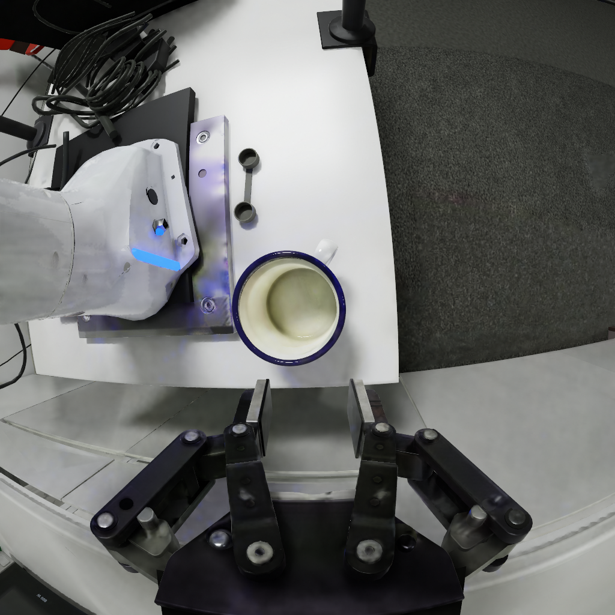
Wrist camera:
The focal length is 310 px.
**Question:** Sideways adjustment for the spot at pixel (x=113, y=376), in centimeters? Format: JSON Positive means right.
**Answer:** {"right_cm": -27}

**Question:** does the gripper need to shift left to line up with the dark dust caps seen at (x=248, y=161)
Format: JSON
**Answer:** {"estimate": true}

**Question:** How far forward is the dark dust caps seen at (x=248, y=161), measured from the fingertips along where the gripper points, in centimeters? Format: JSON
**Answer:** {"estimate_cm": 22}

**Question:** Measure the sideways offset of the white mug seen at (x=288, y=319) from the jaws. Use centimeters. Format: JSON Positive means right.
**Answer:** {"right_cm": -2}

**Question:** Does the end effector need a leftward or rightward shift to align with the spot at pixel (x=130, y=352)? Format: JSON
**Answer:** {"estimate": "left"}

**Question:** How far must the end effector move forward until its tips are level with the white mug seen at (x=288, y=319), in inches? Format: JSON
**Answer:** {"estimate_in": 7}

